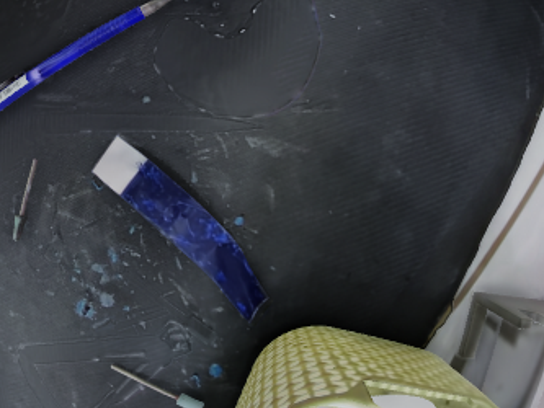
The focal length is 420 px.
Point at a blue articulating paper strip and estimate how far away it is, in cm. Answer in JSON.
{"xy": [129, 177], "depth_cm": 17.9}
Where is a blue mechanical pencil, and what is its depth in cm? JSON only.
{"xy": [46, 66], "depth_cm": 17.1}
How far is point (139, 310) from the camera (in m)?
0.194
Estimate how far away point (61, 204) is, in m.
0.188
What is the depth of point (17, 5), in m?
0.174
